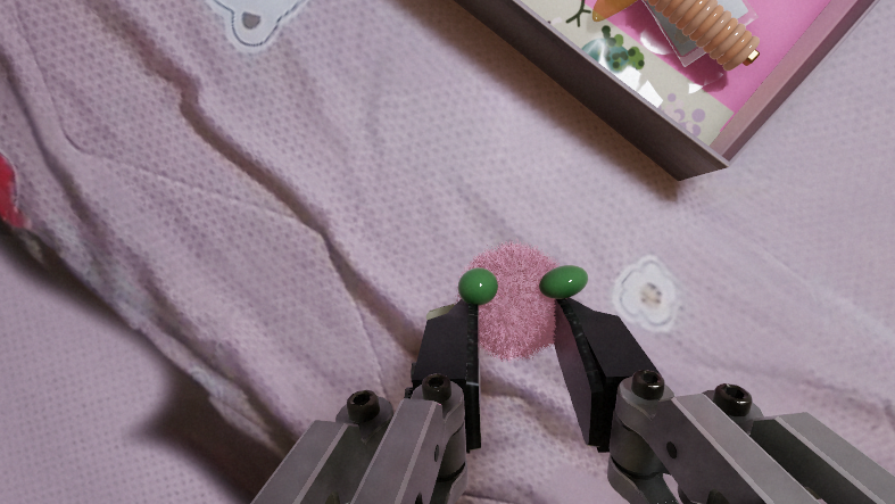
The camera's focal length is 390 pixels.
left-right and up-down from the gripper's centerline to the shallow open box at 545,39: Right: 1.8 centimetres and up: 9.3 centimetres
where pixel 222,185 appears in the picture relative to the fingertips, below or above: Above
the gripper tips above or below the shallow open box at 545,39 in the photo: Below
